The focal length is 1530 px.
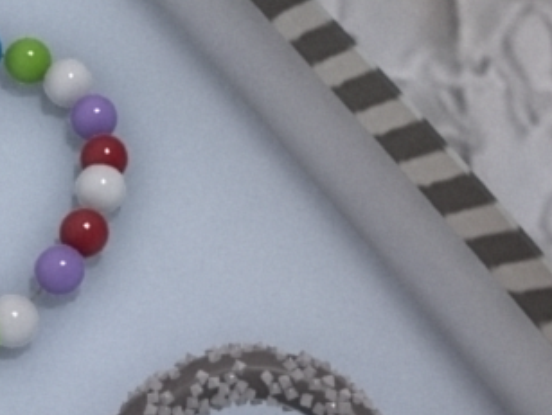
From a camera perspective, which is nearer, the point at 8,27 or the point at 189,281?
the point at 189,281

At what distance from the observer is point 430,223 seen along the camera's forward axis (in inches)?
11.09

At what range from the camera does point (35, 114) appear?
0.306 metres

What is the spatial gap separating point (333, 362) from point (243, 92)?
5.9 centimetres

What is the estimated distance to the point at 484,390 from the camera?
0.946ft

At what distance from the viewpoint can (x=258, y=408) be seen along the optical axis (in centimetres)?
28.2

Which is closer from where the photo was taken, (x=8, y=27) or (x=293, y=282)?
(x=293, y=282)

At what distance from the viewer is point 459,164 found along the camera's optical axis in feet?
0.883

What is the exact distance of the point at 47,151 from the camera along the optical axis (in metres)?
0.302

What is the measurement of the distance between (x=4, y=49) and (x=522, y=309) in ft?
0.387

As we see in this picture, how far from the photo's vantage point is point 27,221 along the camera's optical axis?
29.5cm

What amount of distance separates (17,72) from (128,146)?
27 mm

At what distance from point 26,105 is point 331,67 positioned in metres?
0.065

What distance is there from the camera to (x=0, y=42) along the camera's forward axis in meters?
0.306

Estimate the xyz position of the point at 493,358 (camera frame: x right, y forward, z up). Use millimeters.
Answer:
(39, 284, -27)

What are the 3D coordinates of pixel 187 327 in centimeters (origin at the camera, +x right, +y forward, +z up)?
(-1.7, 28.8, -2.3)

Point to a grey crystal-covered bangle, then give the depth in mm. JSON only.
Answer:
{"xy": [313, 388], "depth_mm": 235}
